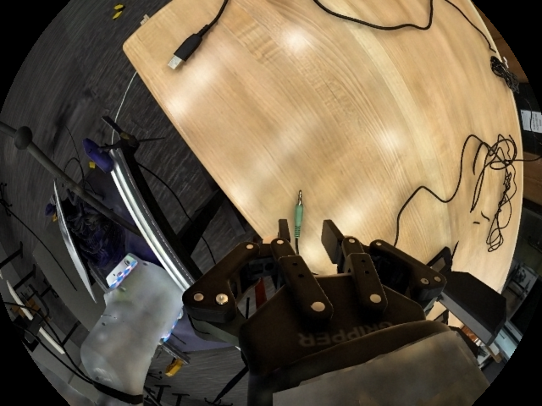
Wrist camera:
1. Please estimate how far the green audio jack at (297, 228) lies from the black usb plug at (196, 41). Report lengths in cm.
About 21.8 centimeters.
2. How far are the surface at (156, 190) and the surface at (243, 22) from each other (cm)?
About 127.4 centimeters.
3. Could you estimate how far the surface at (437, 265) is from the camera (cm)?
About 23.7 centimeters.
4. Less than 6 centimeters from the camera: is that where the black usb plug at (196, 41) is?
No.
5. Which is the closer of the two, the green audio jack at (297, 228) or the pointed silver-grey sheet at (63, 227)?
The green audio jack.
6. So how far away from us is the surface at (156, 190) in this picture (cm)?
About 116.6 centimeters.
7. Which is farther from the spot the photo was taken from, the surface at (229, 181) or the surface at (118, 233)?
The surface at (118, 233).
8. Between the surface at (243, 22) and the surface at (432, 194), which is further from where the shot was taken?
The surface at (432, 194).
